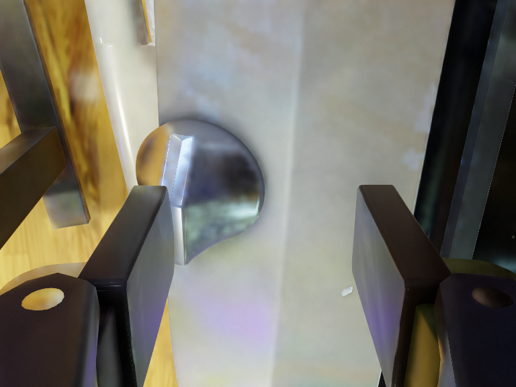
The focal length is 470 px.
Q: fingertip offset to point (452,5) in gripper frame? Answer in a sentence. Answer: In the tool frame, point (452,5) is offset from the fingertips by 60 mm to the right, 44 mm up and 68 mm forward.
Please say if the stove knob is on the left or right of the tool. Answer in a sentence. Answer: Relative to my fingers, the stove knob is on my left.
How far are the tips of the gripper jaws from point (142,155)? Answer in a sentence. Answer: Point (142,155) is located 91 mm from the end effector's fingertips.
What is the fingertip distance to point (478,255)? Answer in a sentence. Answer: The Euclidean distance from the gripper fingertips to point (478,255) is 170 mm.
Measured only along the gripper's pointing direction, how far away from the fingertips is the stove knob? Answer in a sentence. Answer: Ignoring sideways offset, the stove knob is ahead of the fingertips along the gripper's pointing direction by 59 mm.
